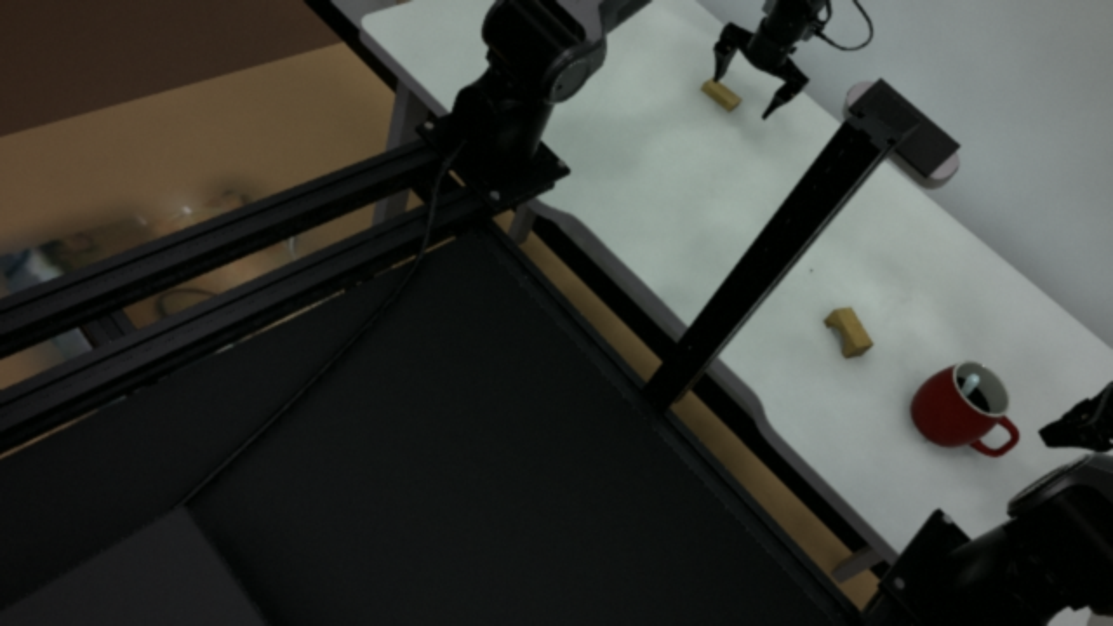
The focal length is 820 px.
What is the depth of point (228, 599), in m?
0.495
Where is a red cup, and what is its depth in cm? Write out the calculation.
Pixel: (948, 430)
Opposite edges: (942, 370), (984, 455)
Size in the image = sqrt((984 - 942)^2 + (455 - 370)^2) = 95 px
Actual size: about 11.9 cm
Distance = focal length * actual size / size in the image = 820 * 11.9 / 95 = 102.7 cm
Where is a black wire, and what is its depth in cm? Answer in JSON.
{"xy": [294, 397], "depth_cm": 64.9}
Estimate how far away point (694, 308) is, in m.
1.030
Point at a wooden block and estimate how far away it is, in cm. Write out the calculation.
Pixel: (849, 329)
Opposite edges: (834, 309), (862, 356)
Size in the image = sqrt((862 - 834)^2 + (356 - 309)^2) = 55 px
Actual size: about 6.9 cm
Distance = focal length * actual size / size in the image = 820 * 6.9 / 55 = 102.9 cm
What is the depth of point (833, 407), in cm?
100.4
